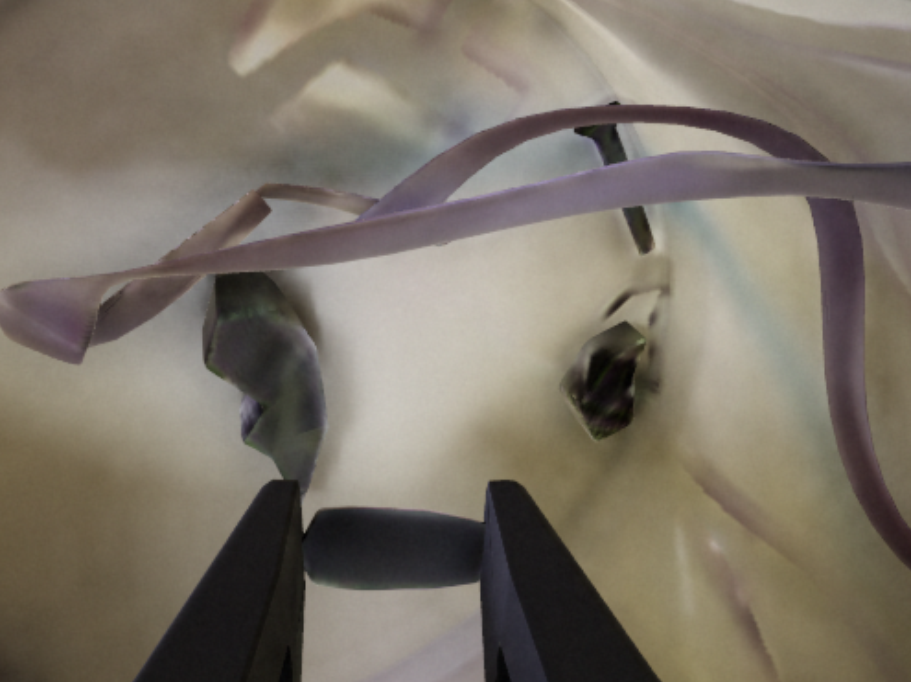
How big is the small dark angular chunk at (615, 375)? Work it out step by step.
Actual span ≈ 1.6 cm
Endpoints: (574, 417), (645, 345)
Span in the image = √((645 - 574)² + (417 - 345)²) = 101 px
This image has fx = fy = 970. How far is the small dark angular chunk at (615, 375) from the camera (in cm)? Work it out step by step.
Depth = focal length · actual span / span in the image = 970 · 1.6 / 101 = 15.4 cm
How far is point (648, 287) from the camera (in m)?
0.146
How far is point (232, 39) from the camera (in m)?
0.115
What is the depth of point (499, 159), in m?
0.131
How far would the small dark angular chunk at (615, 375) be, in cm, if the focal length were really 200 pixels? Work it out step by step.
Depth = focal length · actual span / span in the image = 200 · 1.6 / 101 = 3.2 cm
